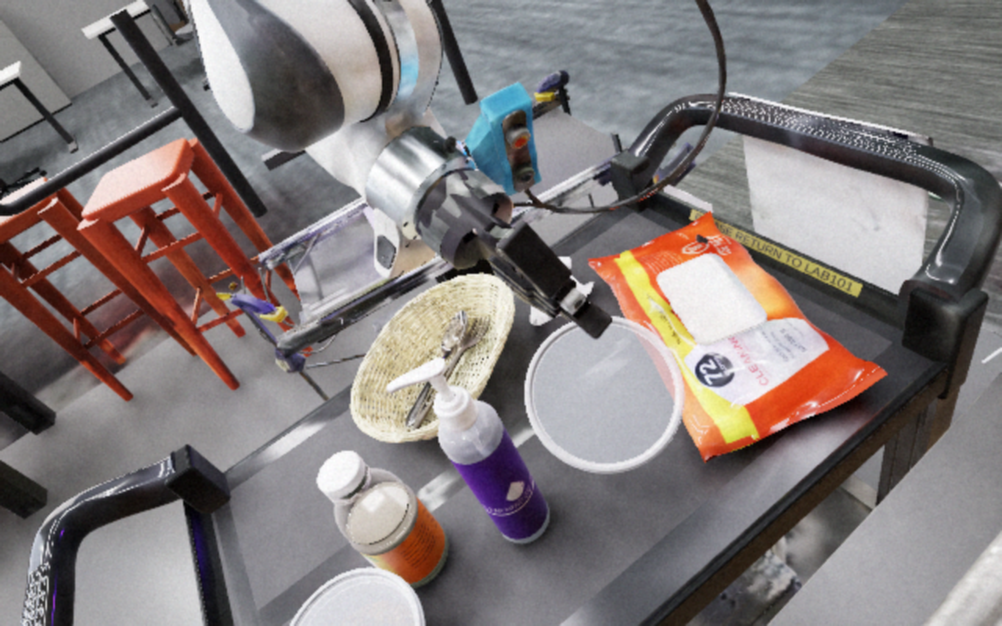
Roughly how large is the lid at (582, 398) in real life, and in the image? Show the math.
True size ≈ 11.8 cm
Endpoints: (526, 407), (683, 384)
Size in the image = √((683 - 526)² + (407 - 384)²) = 159 px
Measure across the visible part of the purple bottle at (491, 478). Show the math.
True size ≈ 4.6 cm
Endpoints: (471, 490), (522, 460)
Size in the image = √((522 - 471)² + (490 - 460)²) = 59 px
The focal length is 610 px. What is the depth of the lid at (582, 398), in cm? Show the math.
Distance from the camera = focal length × true size / size in the image = 610 × 11.8 / 159 = 45.3 cm
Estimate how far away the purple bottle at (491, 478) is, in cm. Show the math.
Distance from the camera = focal length × true size / size in the image = 610 × 4.6 / 59 = 47.6 cm
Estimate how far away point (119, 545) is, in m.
1.833
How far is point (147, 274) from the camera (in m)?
1.854
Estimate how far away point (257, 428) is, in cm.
200.0
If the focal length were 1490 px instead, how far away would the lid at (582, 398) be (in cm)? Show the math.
Distance from the camera = focal length × true size / size in the image = 1490 × 11.8 / 159 = 110.6 cm
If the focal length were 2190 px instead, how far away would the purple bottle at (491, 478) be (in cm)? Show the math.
Distance from the camera = focal length × true size / size in the image = 2190 × 4.6 / 59 = 170.7 cm
